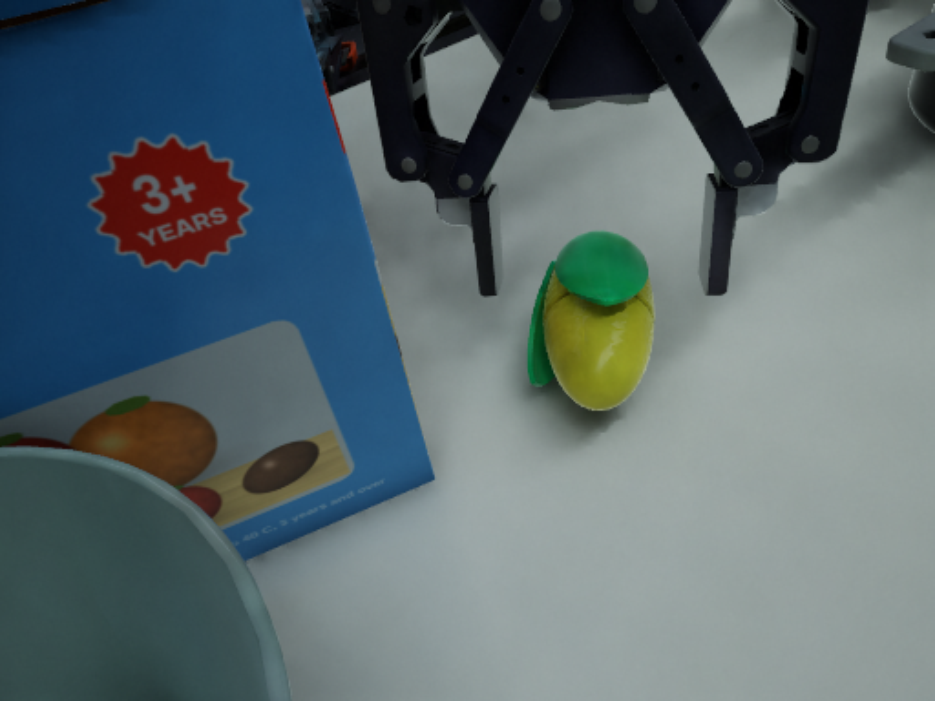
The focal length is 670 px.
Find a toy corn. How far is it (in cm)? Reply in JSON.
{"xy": [581, 302], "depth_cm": 22.5}
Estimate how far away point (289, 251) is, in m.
0.151
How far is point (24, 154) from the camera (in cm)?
11.9
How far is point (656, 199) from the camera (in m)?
0.327
